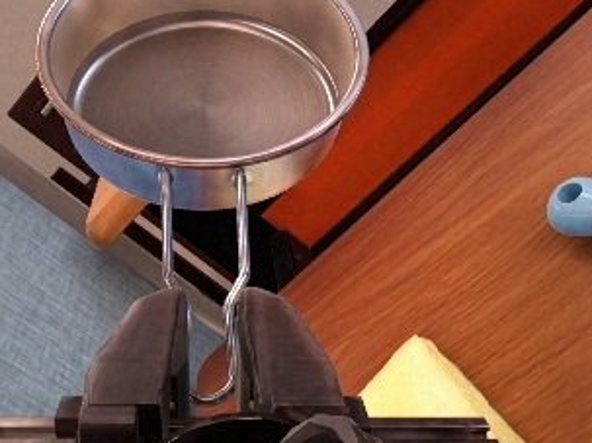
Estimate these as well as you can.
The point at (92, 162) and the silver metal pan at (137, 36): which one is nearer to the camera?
the point at (92, 162)
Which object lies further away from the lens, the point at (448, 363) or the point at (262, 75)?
the point at (448, 363)
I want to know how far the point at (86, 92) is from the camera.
~9.2 inches
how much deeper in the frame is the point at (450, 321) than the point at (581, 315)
~1.9 inches
